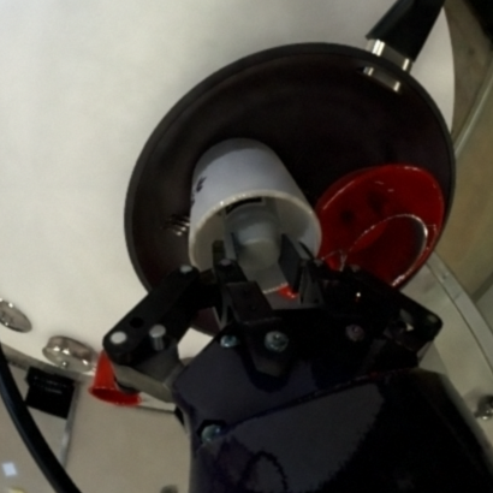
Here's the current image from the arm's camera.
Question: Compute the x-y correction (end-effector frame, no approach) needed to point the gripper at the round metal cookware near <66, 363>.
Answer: Left by 28.0 cm / down by 29.2 cm.

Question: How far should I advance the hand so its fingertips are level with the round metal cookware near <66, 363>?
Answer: 11.9 cm.

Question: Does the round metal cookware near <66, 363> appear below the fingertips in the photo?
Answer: Yes.

